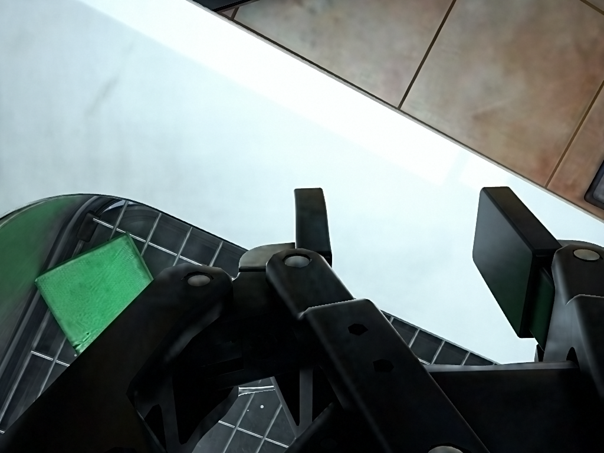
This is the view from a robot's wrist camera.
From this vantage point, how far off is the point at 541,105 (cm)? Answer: 126.4 cm
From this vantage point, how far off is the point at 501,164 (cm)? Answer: 127.7 cm
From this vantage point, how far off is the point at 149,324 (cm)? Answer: 10.4 cm
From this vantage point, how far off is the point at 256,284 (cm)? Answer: 12.6 cm
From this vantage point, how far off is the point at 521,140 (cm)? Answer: 127.3 cm
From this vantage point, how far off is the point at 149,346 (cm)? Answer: 9.8 cm
